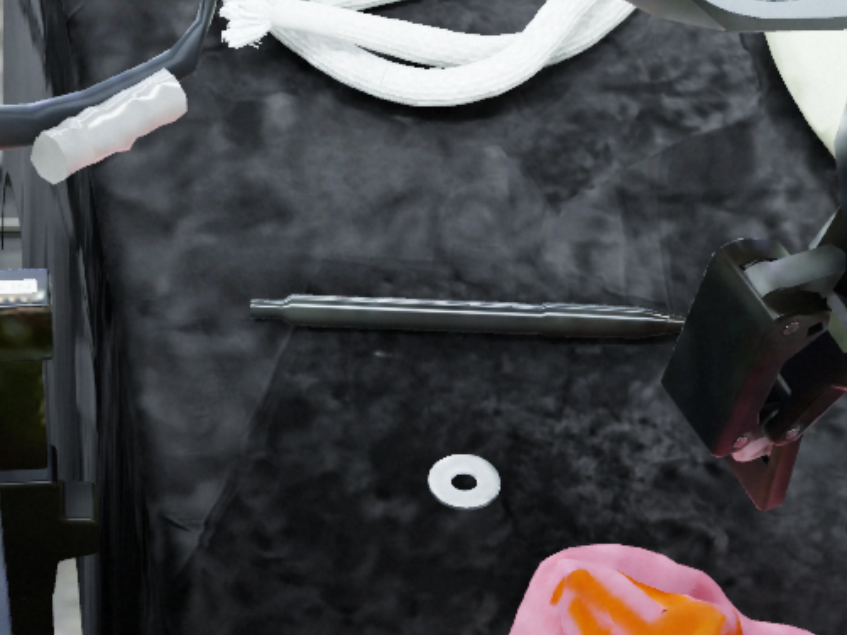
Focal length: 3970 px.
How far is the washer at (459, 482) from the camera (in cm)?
125.1
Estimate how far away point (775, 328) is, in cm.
100.1
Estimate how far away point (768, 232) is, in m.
1.311
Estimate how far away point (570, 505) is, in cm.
123.4
